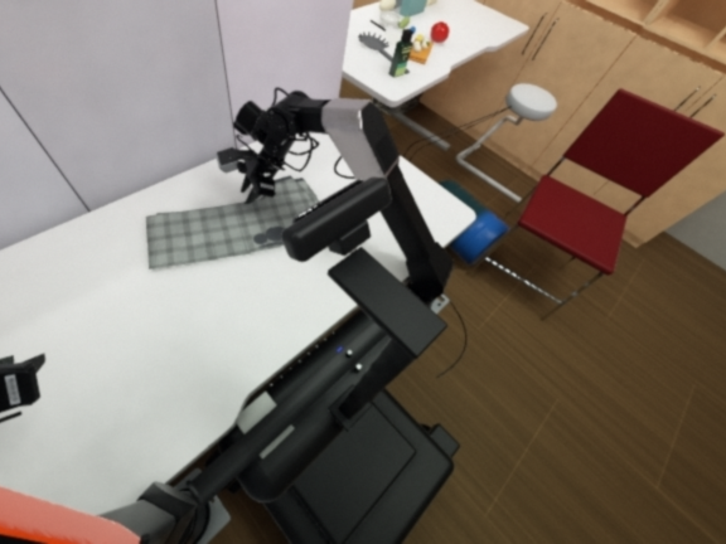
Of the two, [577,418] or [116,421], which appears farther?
[577,418]

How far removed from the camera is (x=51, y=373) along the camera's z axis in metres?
0.53

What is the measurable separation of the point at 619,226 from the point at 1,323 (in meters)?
2.05

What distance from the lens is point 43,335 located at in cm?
55.8

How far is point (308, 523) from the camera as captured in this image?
0.88m

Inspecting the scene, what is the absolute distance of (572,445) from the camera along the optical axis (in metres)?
1.45

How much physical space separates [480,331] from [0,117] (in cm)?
172.2

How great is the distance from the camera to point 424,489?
38.97 inches

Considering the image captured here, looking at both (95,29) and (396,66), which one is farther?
(396,66)

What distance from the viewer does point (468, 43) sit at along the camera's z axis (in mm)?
1587

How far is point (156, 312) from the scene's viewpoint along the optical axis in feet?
2.06

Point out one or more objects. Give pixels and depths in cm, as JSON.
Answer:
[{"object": "red chair", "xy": [669, 139], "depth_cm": 136.4}, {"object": "green bottle", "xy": [406, 45], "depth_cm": 121.1}]

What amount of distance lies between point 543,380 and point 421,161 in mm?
1469

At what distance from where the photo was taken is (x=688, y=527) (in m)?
1.38

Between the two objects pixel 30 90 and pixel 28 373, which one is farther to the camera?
pixel 30 90

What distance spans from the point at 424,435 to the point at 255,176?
92.1 cm

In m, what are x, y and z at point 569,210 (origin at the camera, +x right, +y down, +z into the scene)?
(0.883, -0.269, 1.531)

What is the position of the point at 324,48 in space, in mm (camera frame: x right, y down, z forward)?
(-115, -629, 915)
